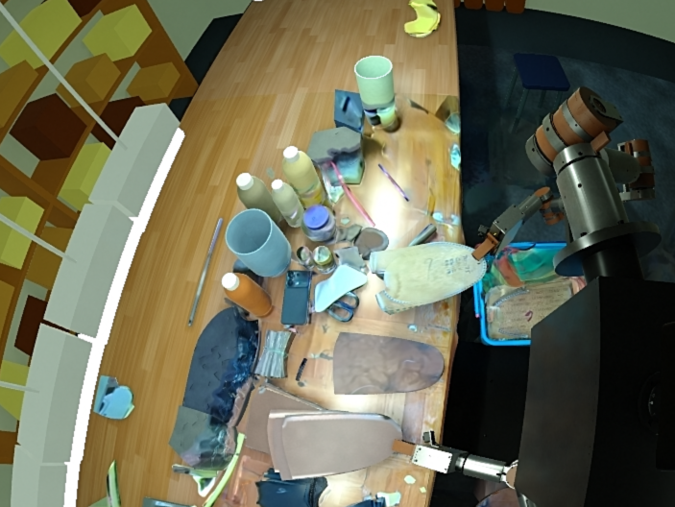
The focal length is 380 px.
Q1. Report the depth difference of the blue plastic basket @ <508, 343> with respect to pixel <607, 296>.
(a) 105.7 centimeters
(b) 65.2 centimeters
A1. (b)

Q2. Checking: how far is the light blue container @ <253, 243> from the blue plastic basket @ <508, 343>?
(a) 80.0 centimeters
(b) 38.5 centimeters
A2. (a)

Q3. So how far away from us is pixel <369, 251> in this picture?
(a) 103.7 centimeters
(b) 211.9 centimeters
A3. (a)

Q4. Which has more distance from the camera: pixel <595, 289> or pixel <530, 315>?
(a) pixel <595, 289>
(b) pixel <530, 315>
A4. (b)

